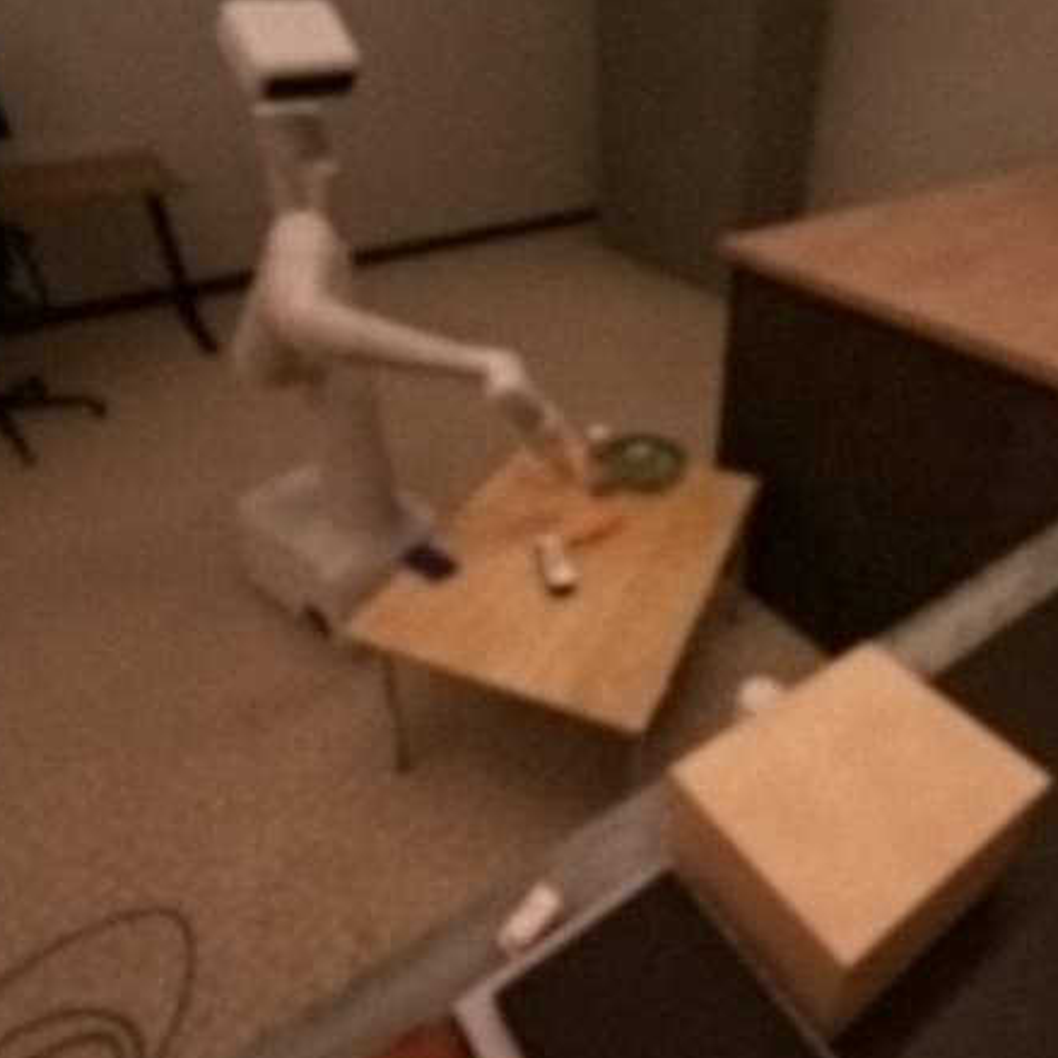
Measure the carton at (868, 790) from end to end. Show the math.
Actual size ≈ 25.1 cm
Endpoints: (728, 927), (954, 708)
Size in the image = √((954 − 728)² + (927 − 708)²) = 315 px
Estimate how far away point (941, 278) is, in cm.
157.4
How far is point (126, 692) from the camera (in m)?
1.912
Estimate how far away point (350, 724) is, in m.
1.837
